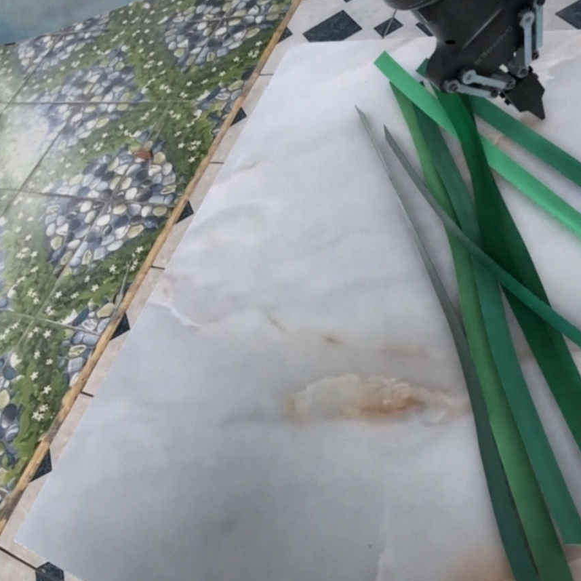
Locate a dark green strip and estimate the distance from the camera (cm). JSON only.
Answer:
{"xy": [526, 263], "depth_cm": 44.8}

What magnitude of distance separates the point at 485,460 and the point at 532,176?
23.5cm

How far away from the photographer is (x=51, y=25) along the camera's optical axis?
251 mm

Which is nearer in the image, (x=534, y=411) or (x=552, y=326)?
(x=534, y=411)

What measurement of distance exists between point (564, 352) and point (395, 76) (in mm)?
318

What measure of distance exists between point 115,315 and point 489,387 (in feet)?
3.179

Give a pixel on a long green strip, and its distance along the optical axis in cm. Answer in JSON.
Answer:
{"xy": [579, 170], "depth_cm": 46.8}

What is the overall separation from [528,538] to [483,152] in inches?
12.13

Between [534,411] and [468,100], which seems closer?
[534,411]

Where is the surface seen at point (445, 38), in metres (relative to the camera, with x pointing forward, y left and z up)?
(0.424, -0.109, 0.177)

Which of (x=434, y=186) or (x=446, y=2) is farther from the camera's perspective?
(x=434, y=186)

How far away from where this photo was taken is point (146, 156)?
1.713 meters

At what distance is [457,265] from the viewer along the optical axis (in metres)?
0.464

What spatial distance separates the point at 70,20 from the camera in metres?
0.256

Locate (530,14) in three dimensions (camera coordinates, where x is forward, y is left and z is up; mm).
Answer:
(424, -168, 194)

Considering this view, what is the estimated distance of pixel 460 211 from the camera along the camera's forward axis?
48.9cm

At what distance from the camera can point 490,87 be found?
46.7cm

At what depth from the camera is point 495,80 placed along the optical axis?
0.453 metres

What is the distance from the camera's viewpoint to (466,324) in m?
0.432
